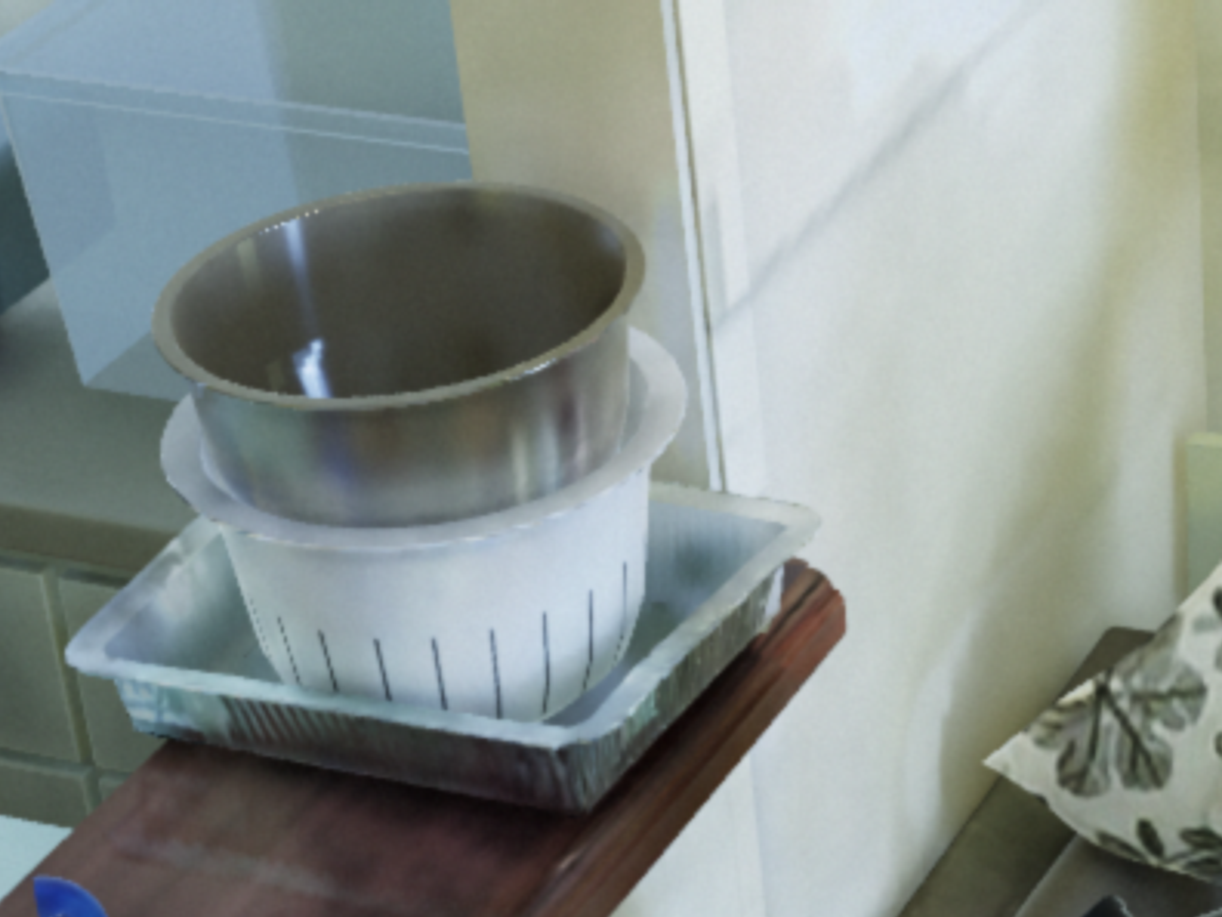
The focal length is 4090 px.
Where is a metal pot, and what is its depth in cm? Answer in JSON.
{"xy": [433, 375], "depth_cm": 214.3}
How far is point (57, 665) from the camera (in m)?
2.754
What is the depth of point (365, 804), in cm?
204.5
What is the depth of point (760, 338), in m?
2.255
